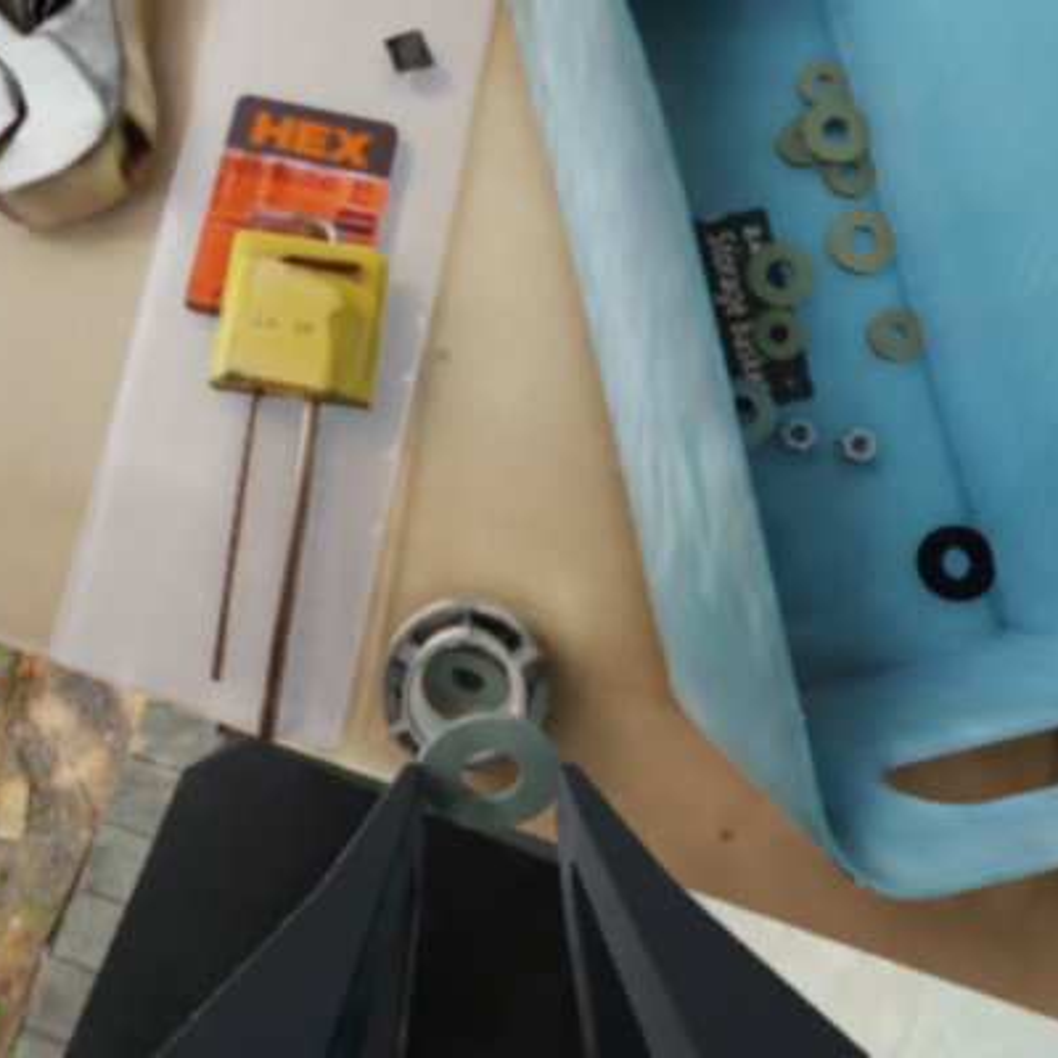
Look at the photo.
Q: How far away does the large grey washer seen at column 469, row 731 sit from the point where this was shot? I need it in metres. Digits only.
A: 0.089
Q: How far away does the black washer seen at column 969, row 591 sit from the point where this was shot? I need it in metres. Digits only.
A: 0.165
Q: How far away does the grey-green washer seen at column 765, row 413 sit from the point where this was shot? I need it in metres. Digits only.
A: 0.169
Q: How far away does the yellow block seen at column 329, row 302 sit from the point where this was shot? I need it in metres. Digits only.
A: 0.154
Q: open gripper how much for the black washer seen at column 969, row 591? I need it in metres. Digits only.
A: 0.025
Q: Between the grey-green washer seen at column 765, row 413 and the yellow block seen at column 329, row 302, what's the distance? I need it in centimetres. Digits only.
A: 14.1
